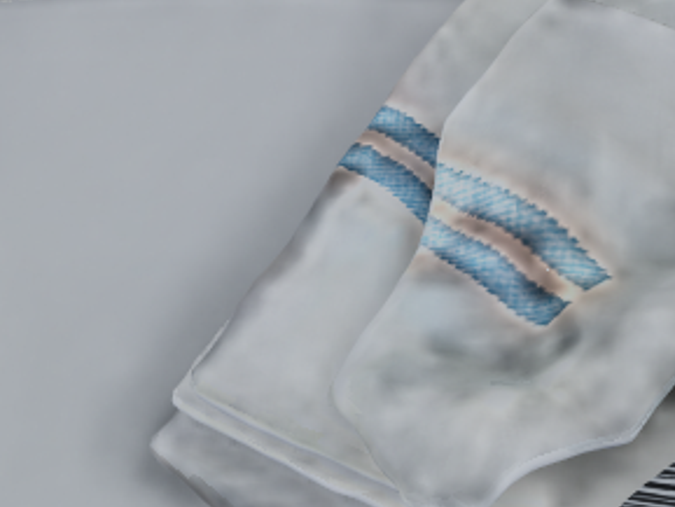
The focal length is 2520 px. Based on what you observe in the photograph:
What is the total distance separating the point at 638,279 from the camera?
0.56 m

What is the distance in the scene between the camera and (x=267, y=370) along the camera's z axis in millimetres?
582

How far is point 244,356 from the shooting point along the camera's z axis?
0.58 m

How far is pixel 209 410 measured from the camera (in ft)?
1.93

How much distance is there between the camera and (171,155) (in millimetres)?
673

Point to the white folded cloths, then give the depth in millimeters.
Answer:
[617, 213], 575 millimeters

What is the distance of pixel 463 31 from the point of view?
2.104ft

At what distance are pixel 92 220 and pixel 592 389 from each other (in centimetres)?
17.4

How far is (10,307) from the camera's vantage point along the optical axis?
0.65 m

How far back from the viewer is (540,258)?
57.2 cm

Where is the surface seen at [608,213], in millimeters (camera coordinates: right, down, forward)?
(61, -9, 574)

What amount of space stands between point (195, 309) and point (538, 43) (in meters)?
0.11

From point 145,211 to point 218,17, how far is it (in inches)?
2.82

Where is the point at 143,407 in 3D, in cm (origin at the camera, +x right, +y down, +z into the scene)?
(-4.8, 3.8, 62.2)

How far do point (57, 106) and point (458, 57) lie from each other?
120mm
